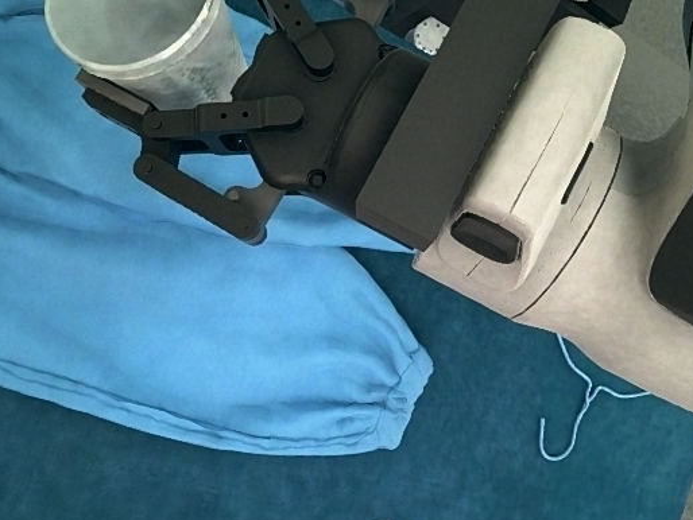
> Please tell me whether point (351,449) or point (119,169) is farther from the camera.
point (351,449)
> What depth would a depth sensor at the camera report for point (92,139)? I need it in centimeters. Just the number.
38.0
> Checking: how far is point (34,372) from my camera right now? I need it in centimeters. Just the number.
39.6
> Next, the distance between point (30,353) and point (351,449). I need it in centimeters. Just the number.
27.3
> Estimate the distance between the camera and point (545,72). I need it in centimeters. Just the number.
14.7
> how far point (34,372) from point (306,288)
I need it in centimeters. Just the number.
21.6
> Point (545,72) and point (92,139): distance? I need it in centimeters. Just the number.
33.2
> Is point (306,288) less than 99 centimeters away from where the picture was taken? Return a boolean.
True
